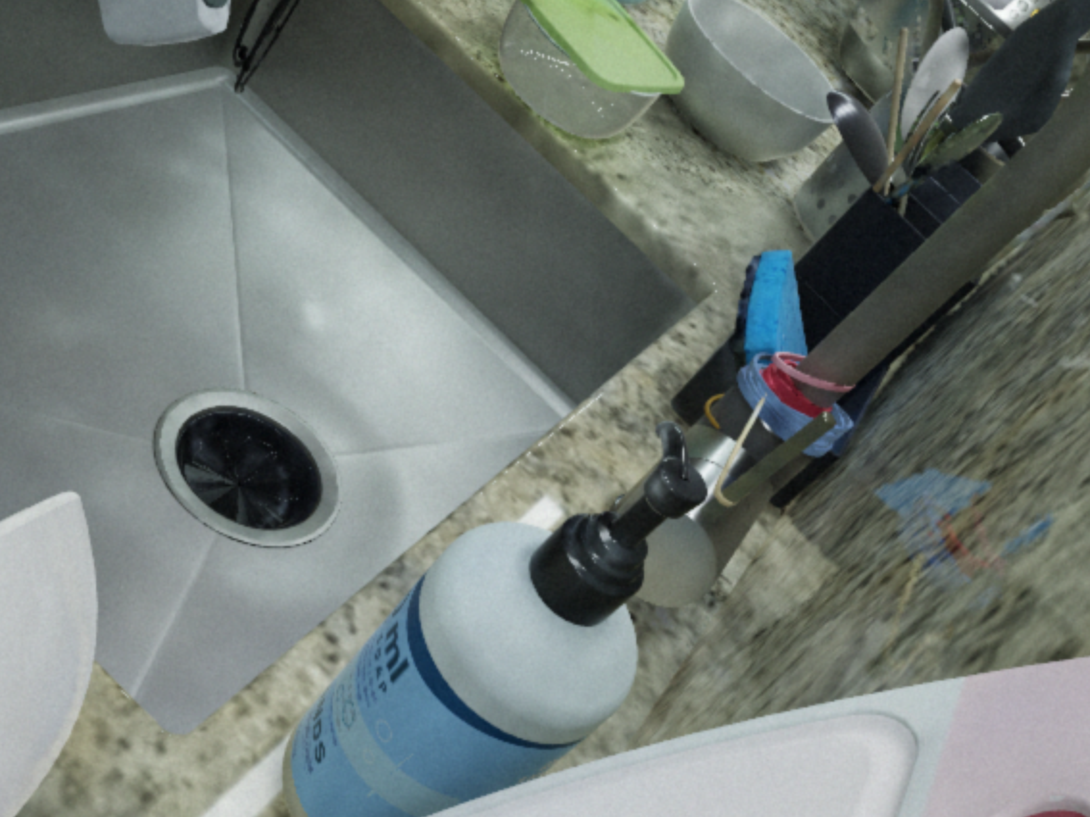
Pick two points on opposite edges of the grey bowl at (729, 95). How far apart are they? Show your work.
Physical size: about 14.2 cm
Edges: (671, 25), (814, 140)
Size in the image = sqrt((814 - 671)^2 + (140 - 25)^2) = 184 px
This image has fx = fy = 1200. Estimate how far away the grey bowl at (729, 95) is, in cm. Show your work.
Distance = focal length * physical size / size in the image = 1200 * 14.2 / 184 = 92.6 cm
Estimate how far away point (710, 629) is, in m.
0.55
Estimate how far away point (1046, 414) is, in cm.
35.8
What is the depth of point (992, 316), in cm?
61.1
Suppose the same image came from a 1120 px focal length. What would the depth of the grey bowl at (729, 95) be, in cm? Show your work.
Distance = focal length * physical size / size in the image = 1120 * 14.2 / 184 = 86.4 cm
